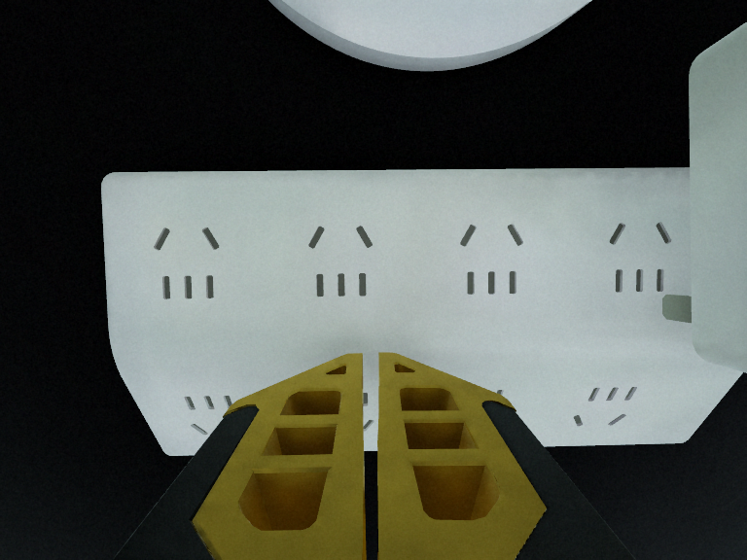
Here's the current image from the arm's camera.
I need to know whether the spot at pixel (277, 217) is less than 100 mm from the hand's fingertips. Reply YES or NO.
YES

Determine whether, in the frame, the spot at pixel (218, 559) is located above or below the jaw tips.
Below

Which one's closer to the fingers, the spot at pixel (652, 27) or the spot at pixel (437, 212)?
The spot at pixel (437, 212)

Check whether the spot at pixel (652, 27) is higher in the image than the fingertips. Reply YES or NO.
YES

